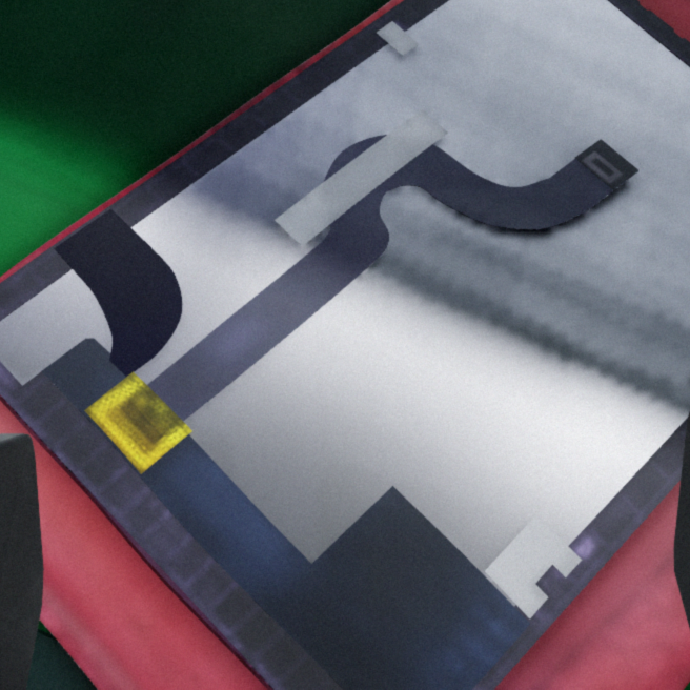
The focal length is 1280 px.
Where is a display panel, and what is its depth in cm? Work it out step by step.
Pixel: (298, 290)
Endpoints: (258, 102), (639, 526)
Apparent size = sqrt((639 - 258)^2 + (526 - 102)^2) = 570 px
True size: about 15.3 cm
Distance = focal length * true size / apparent size = 1280 * 15.3 / 570 = 34.4 cm
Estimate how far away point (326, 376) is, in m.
0.322
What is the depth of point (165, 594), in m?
0.292
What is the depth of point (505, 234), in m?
0.352
